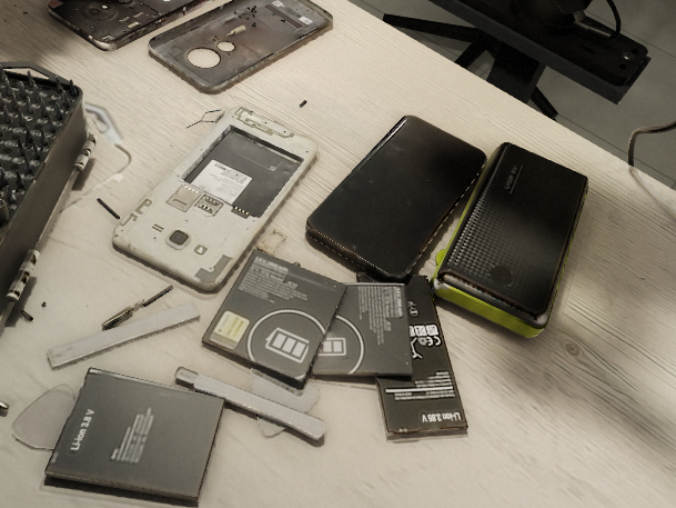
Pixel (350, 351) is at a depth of 0.362m.
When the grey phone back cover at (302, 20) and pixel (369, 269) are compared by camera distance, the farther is the grey phone back cover at (302, 20).
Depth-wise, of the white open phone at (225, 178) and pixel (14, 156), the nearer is pixel (14, 156).
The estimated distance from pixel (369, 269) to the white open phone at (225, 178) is 0.116m.
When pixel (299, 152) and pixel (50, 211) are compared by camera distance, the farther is pixel (299, 152).
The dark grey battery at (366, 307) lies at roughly 0.381m from the camera.
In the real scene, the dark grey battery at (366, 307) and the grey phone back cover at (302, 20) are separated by 0.296m, point to point.
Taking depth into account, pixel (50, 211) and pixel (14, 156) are 0.037m apart.
